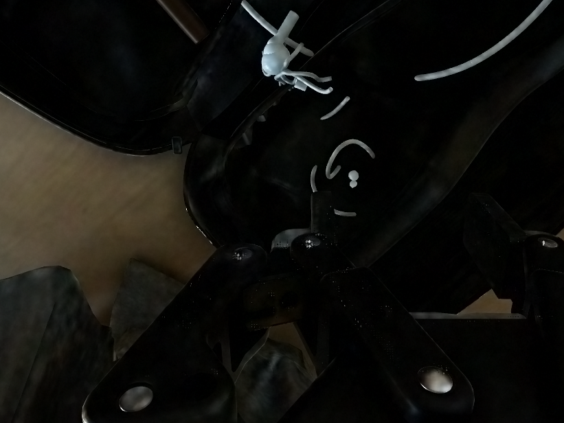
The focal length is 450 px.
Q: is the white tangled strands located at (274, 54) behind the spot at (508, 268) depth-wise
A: Yes.
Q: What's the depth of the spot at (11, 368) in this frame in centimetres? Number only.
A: 12.9
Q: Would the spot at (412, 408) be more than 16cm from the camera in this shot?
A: No.
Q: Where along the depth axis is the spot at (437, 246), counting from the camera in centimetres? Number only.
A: 24.8
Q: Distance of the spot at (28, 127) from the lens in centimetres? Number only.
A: 24.8
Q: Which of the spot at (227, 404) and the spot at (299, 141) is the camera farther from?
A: spot at (299, 141)
